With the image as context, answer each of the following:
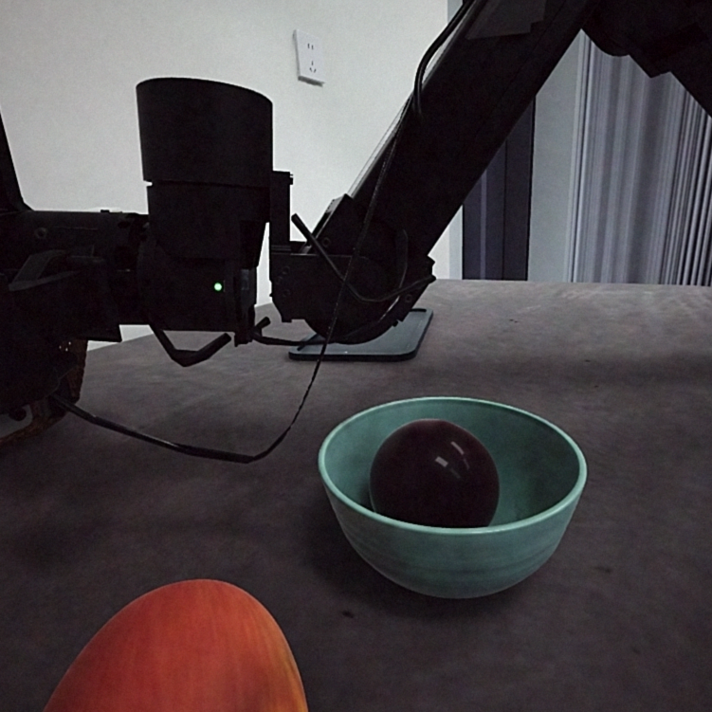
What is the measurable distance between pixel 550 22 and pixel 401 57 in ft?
4.108

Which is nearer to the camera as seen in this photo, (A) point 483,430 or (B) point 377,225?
(B) point 377,225

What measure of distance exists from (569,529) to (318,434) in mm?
193

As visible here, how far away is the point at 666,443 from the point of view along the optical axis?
31.0 centimetres

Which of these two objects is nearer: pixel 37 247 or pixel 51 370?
pixel 51 370

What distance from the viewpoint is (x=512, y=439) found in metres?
0.245

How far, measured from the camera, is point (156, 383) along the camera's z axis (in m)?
0.511

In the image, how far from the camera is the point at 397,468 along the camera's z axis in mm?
198

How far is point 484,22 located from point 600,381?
0.331 metres

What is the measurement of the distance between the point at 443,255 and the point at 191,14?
1075 millimetres

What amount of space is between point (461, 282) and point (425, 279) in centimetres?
86.2

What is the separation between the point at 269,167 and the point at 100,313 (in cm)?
10.7

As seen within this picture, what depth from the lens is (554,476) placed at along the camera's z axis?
216mm

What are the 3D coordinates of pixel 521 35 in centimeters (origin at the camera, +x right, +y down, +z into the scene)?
(7.9, -15.2, 21.0)

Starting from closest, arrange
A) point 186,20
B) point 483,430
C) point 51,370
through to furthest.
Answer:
point 51,370 → point 483,430 → point 186,20

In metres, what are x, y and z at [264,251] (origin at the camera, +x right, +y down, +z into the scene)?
(-0.195, -0.222, 0.942)

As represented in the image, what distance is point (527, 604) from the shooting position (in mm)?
193

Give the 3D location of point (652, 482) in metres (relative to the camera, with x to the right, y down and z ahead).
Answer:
(0.181, 0.077, 0.269)

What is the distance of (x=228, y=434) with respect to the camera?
37.2 cm

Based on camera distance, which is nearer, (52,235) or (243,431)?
(52,235)

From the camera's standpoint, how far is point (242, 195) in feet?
0.679

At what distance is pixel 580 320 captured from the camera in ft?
2.093

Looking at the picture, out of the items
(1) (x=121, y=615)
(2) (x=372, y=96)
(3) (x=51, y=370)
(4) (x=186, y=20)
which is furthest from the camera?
(2) (x=372, y=96)
